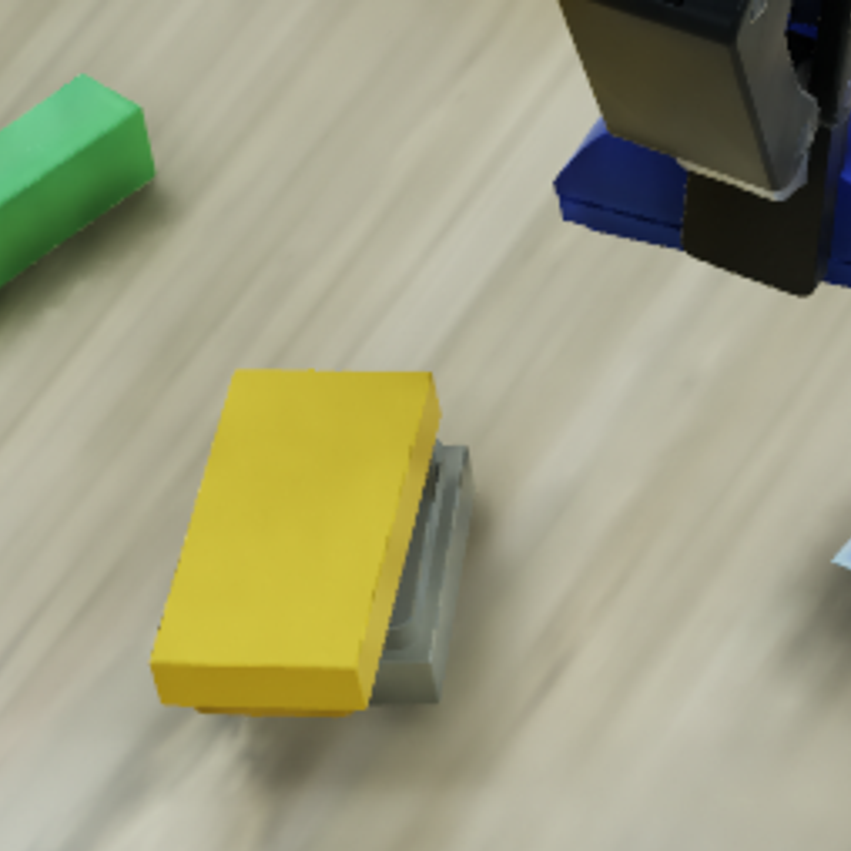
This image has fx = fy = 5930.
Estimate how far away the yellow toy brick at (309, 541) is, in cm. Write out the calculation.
Physical size ≈ 3.3 cm
Opposite edges: (193, 512), (401, 565)
Apparent size = √((401 − 193)² + (565 − 512)²) = 215 px
Distance = focal length × physical size / apparent size = 5930 × 3.3 / 215 = 91.0 cm
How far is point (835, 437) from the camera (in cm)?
93.3
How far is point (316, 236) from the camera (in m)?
0.985
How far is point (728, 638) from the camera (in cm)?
90.4
